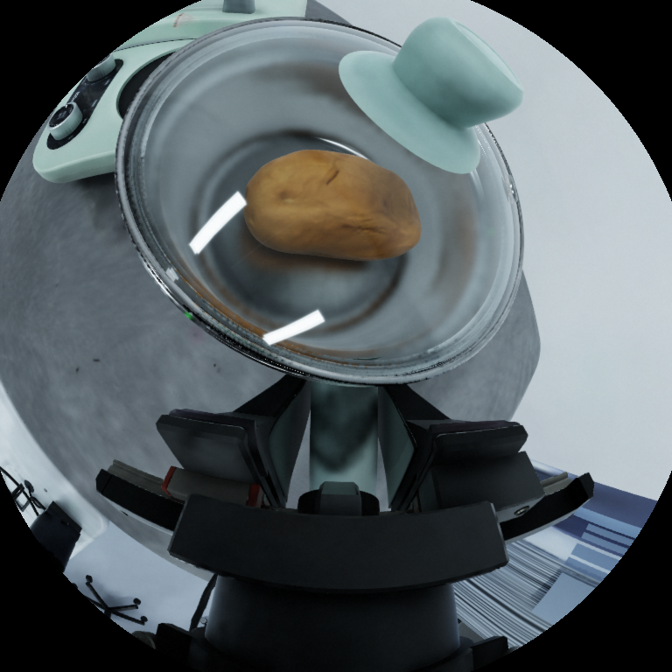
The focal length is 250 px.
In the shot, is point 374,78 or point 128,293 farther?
point 128,293

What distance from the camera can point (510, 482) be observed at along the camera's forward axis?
0.042 m

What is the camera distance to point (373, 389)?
0.089 metres

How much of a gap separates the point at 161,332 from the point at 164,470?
13.5 centimetres

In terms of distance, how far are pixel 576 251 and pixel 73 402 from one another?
74.6 centimetres

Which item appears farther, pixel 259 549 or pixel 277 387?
pixel 277 387

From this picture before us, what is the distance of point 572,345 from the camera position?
395 millimetres

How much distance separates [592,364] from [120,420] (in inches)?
32.63

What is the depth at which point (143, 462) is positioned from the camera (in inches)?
6.69

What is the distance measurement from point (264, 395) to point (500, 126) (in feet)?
1.705

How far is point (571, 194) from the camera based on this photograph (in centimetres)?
23.4

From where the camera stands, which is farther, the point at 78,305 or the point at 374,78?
the point at 78,305

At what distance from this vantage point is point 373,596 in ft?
0.075

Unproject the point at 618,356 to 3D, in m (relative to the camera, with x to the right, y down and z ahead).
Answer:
(0.614, 0.045, 0.287)

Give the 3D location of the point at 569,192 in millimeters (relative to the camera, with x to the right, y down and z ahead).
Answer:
(392, -241, 236)

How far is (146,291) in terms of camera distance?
6.69 inches

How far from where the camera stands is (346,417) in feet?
0.278
